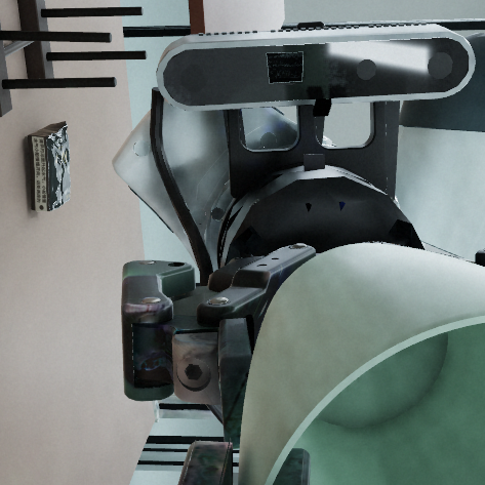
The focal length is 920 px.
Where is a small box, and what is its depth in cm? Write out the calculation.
Pixel: (49, 186)
Edges: (47, 125), (51, 211)
Size in the image = sqrt((51 - 47)^2 + (211 - 125)^2) = 86 px
Real size: about 8.3 cm
Distance from the camera = focal length * real size / size in the image = 920 * 8.3 / 86 = 88.8 cm
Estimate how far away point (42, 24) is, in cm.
82.0
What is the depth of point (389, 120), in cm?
37.3
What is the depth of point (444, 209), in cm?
45.3
